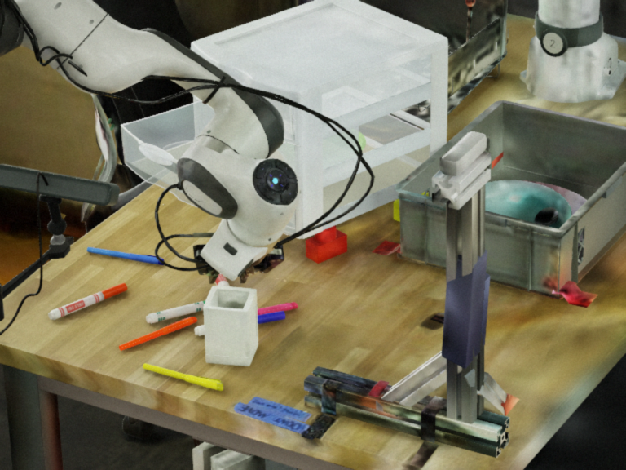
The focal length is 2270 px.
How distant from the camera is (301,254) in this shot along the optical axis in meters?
3.658

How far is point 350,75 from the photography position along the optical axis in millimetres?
3531

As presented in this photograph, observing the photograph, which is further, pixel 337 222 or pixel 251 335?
pixel 337 222

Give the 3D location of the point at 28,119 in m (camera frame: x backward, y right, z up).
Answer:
(-5.108, -0.640, 0.259)

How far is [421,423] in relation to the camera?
10.375ft

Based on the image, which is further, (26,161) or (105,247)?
(26,161)

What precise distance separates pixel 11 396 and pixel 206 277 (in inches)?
14.20

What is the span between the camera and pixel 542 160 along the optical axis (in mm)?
3873

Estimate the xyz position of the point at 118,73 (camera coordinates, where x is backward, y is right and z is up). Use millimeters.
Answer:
(-3198, -274, 227)

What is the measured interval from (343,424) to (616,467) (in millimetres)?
1106

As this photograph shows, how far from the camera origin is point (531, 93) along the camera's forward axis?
4.191m

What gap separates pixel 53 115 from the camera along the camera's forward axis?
16.626ft

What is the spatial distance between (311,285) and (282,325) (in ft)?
0.429

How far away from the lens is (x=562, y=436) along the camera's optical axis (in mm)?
4271

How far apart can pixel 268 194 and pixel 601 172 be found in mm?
842

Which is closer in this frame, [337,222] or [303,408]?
[303,408]

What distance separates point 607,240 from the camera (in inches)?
144.29
